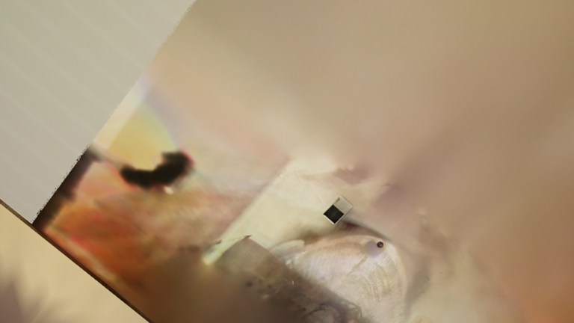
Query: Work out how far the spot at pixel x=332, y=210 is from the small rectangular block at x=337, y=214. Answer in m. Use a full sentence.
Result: The 3D distance between the spot at pixel x=332, y=210 and the small rectangular block at x=337, y=214 comes to 0.03 meters.
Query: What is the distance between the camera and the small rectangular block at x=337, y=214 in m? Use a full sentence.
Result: The distance between the lens and the small rectangular block at x=337, y=214 is 2.71 meters.
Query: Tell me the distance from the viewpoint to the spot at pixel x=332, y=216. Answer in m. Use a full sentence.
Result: From the viewpoint of this photo, the spot at pixel x=332, y=216 is 2.71 meters away.
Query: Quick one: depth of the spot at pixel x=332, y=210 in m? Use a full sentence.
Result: Relative to the camera, the spot at pixel x=332, y=210 sits at a depth of 2.70 meters.
